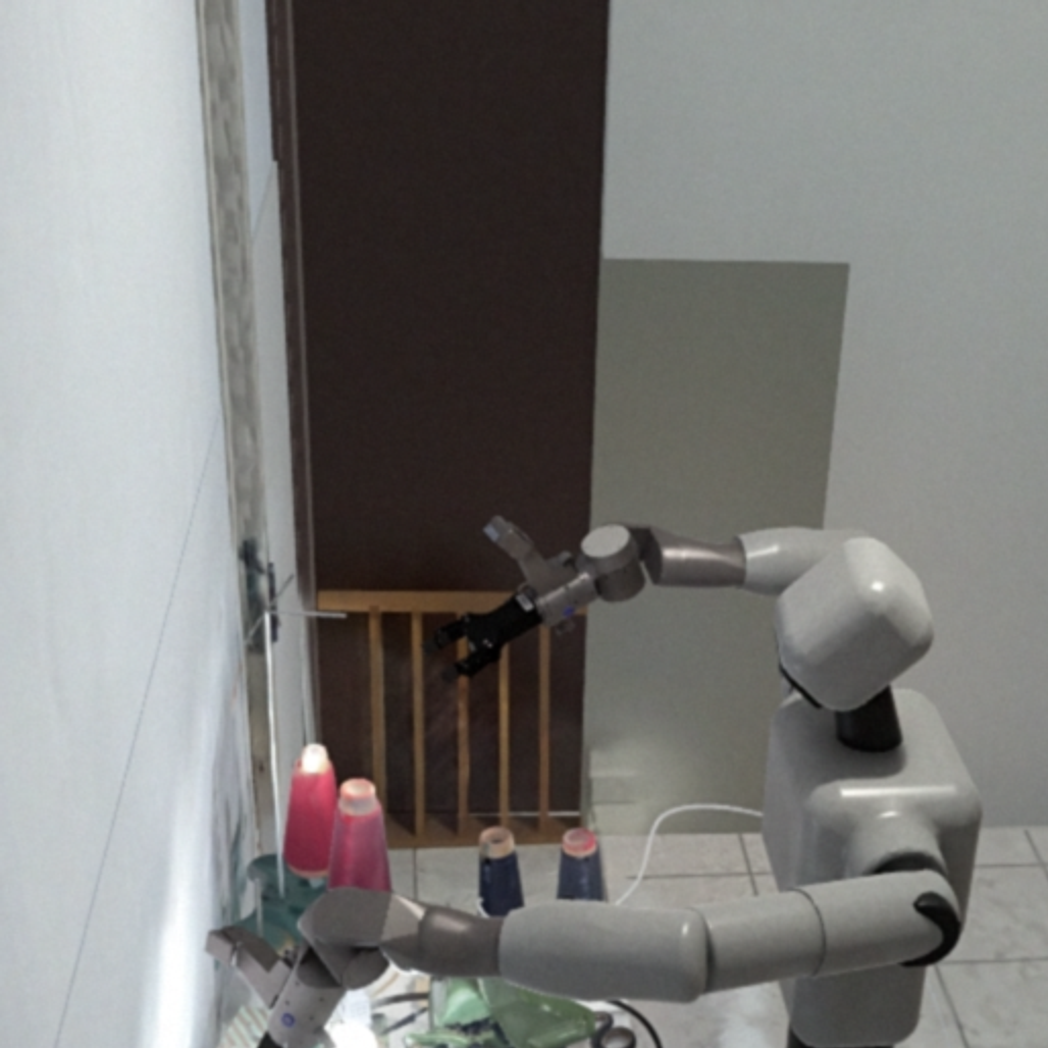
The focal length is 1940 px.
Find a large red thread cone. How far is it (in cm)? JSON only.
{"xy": [353, 826], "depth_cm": 236.8}
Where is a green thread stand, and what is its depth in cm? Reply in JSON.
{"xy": [276, 896], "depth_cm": 246.7}
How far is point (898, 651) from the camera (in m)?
2.008
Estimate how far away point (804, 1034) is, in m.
2.243
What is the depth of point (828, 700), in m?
2.043
